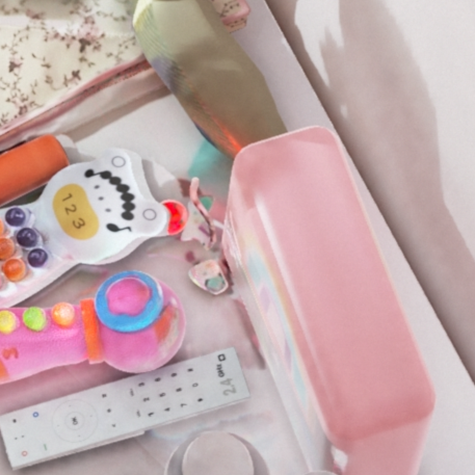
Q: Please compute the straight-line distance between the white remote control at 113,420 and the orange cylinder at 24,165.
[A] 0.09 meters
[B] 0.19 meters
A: B
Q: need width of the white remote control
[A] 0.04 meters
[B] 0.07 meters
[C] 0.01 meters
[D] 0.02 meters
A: A
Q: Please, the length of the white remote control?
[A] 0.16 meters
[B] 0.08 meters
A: A
